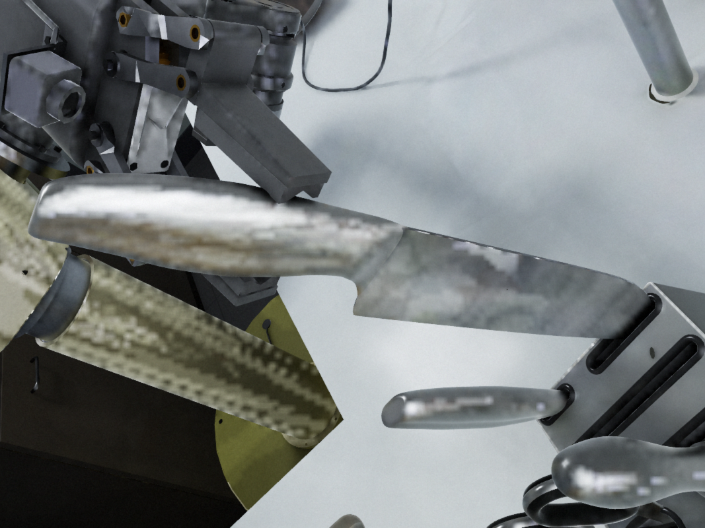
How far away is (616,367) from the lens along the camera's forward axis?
329mm

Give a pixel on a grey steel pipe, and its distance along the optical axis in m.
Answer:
[641, 26], 0.543 m

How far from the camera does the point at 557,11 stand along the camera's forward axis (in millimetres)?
758

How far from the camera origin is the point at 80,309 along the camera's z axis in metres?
0.90

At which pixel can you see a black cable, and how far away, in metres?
[304, 46], 1.093 metres

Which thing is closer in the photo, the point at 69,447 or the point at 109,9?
the point at 109,9

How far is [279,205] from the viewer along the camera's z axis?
223 mm

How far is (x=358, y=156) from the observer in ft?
2.88

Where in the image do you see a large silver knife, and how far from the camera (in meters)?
[361, 255], 0.245 meters

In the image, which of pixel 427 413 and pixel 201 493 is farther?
pixel 201 493

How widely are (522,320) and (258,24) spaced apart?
0.39 meters

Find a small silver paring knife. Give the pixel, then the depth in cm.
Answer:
(519, 404), 33.2 cm

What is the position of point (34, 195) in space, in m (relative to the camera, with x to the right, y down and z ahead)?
(-0.437, -0.094, 0.831)

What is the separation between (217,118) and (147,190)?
43 millimetres

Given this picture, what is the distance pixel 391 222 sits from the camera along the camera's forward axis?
0.806 feet

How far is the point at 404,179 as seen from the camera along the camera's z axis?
0.80 m

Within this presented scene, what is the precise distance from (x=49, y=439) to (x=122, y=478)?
0.20 meters

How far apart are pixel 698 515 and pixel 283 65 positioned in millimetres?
483

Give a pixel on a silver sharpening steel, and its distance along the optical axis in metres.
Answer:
(614, 459), 0.225 metres

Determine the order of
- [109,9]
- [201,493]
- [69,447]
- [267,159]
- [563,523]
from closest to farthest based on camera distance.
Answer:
1. [267,159]
2. [109,9]
3. [563,523]
4. [69,447]
5. [201,493]

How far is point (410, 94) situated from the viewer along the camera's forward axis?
865 millimetres

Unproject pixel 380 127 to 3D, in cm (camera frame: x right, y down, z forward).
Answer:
(4.0, -19.3, 87.4)
